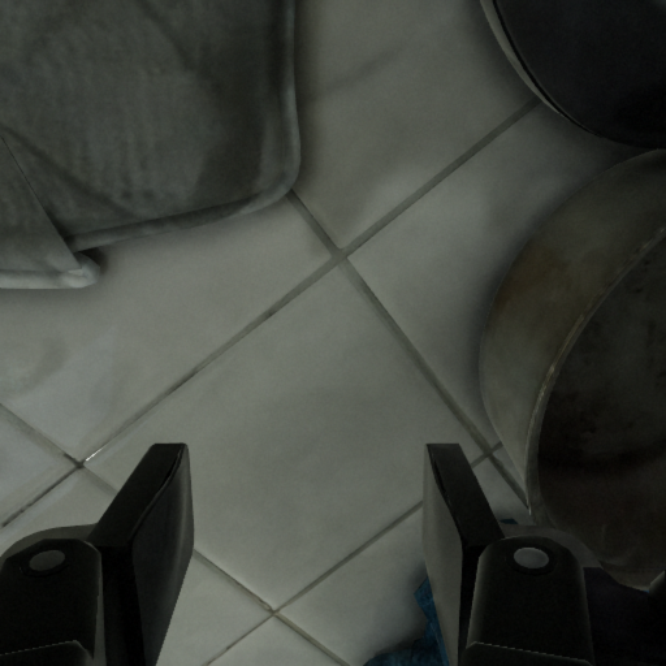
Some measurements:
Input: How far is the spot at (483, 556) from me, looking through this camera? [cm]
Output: Roughly 8.2 centimetres.
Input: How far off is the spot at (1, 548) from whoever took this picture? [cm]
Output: Roughly 23.2 centimetres.
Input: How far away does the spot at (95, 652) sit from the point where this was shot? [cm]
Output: Roughly 6.6 centimetres.
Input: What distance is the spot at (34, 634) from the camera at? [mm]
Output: Roughly 66 millimetres.
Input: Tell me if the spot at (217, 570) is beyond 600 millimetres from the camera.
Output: No.
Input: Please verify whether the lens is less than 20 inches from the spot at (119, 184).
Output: Yes.
